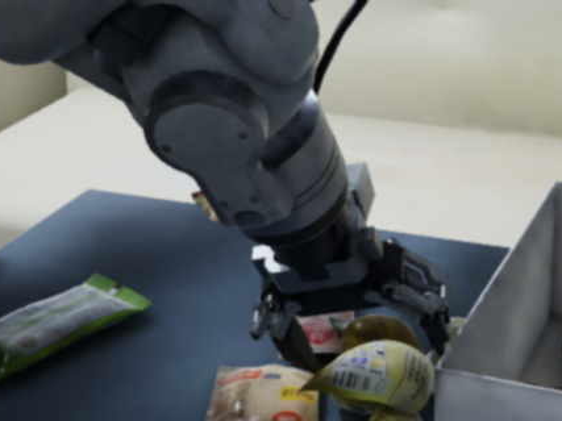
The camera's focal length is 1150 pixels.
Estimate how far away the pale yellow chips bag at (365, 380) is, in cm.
81.0
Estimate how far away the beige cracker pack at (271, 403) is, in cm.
85.7
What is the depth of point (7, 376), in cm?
88.2
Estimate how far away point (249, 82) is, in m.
0.537
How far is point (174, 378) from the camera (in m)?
0.875
